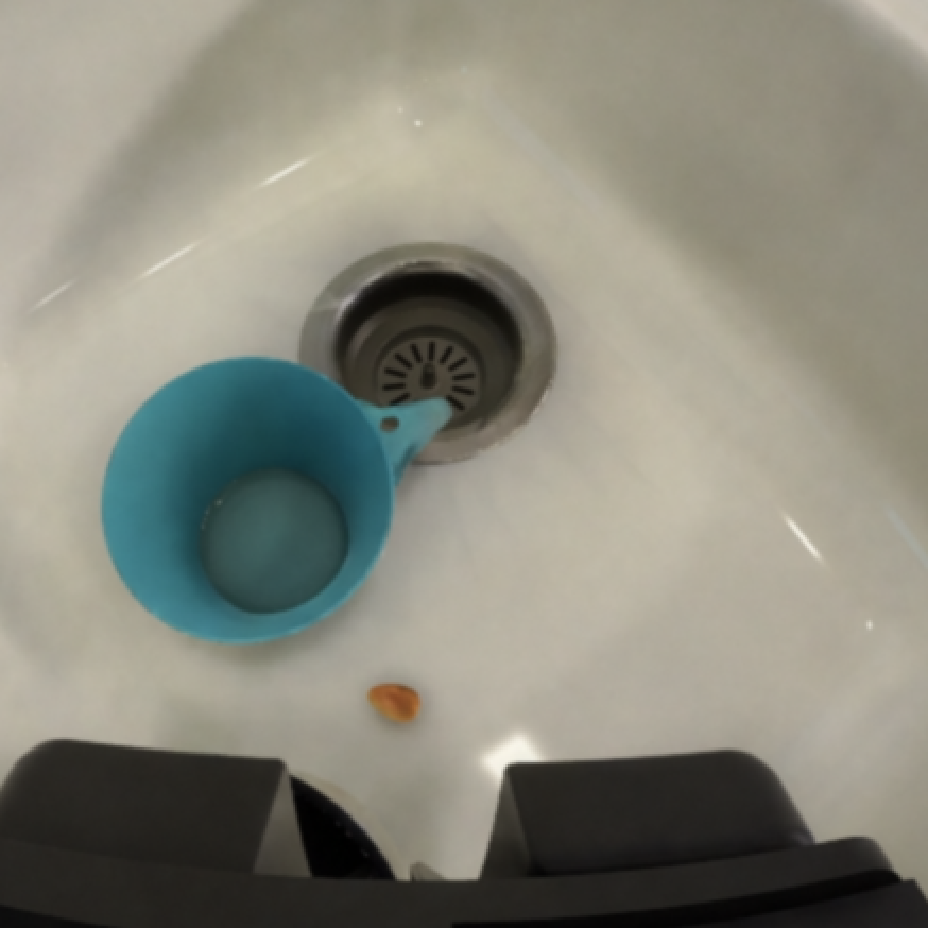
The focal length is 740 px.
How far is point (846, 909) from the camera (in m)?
0.032
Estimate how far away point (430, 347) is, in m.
0.361
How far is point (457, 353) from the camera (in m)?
0.360
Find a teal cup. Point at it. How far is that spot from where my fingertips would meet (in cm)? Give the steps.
Where the fingertips would meet: at (393, 877), depth ≈ 14.1 cm
Teal cup: at (243, 483), depth ≈ 29.1 cm
Forward = object depth − fingertip depth = 29.1 − 14.1 = 15.0 cm
Right of the fingertips ≈ -6.4 cm
Down from the fingertips ≈ -8.2 cm
Total distance = √(forward² + right² + down²) = √(15.0² + (-6.4)² + (-8.2)²) = 18.3 cm
